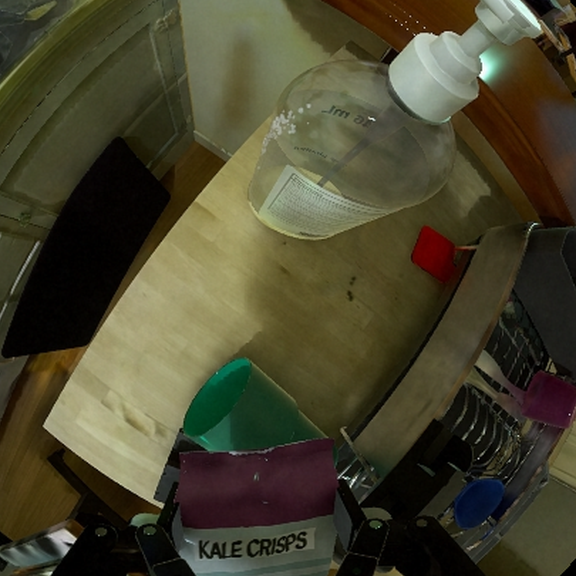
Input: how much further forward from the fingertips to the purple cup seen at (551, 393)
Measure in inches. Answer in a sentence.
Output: The forward offset of the purple cup seen at (551, 393) from the gripper's fingertips along the tool axis is 3.8 inches.
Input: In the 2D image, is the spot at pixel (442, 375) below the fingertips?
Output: No.
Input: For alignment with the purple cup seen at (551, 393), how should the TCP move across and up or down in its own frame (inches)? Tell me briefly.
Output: Move 16.0 inches to the right and 1.3 inches down.
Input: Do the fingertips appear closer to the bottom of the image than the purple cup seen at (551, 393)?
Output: Yes.
